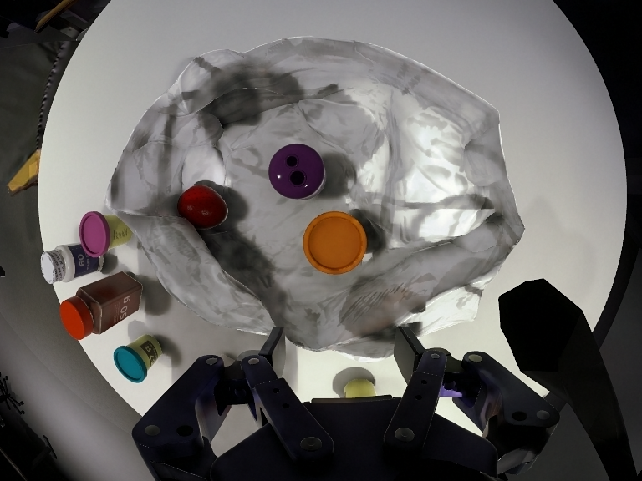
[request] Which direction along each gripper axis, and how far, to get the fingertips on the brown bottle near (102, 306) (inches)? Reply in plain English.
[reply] Move the gripper 9.3 inches left, 0.5 inches down and 1.8 inches forward.
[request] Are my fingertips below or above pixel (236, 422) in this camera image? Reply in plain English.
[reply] In the camera image, the fingertips are above pixel (236, 422).
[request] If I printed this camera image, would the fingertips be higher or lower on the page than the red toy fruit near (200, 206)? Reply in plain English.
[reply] The fingertips are lower in the camera image.
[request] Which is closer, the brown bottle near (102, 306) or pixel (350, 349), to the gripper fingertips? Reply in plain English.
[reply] It's pixel (350, 349) that's closer.
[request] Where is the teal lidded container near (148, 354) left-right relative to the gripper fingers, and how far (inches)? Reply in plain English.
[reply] I'd say 8.8 inches left.
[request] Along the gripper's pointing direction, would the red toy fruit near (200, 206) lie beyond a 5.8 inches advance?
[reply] no
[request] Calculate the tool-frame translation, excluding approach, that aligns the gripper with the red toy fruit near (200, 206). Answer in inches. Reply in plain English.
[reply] To center the red toy fruit near (200, 206) on the tool axis, the gripper moves 4.7 inches left and 3.3 inches up.
